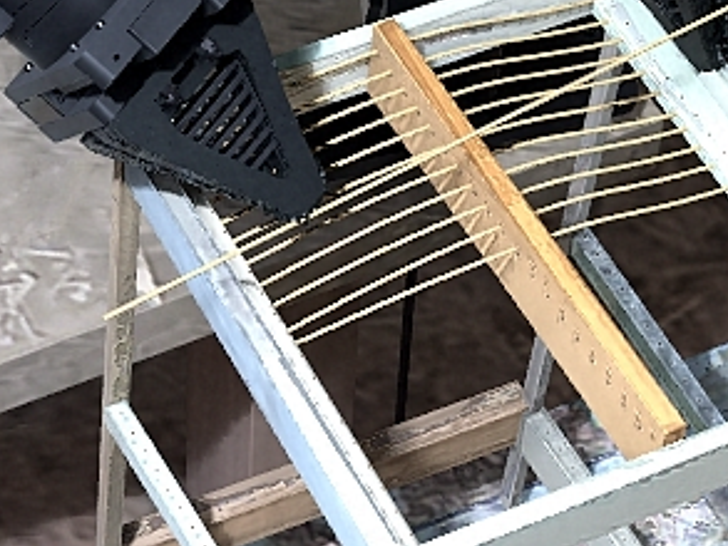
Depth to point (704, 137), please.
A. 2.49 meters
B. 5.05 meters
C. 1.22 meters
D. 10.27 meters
C.
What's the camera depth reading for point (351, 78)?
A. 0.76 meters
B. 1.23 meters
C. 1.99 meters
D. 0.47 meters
B.
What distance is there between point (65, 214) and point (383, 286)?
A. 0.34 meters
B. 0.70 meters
B.
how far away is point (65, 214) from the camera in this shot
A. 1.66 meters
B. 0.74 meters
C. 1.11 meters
A.
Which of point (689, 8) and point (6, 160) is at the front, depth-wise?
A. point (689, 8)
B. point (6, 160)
A.
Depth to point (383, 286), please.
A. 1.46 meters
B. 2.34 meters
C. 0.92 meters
B.
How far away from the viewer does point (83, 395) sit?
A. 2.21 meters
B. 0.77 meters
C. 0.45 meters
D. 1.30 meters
A.
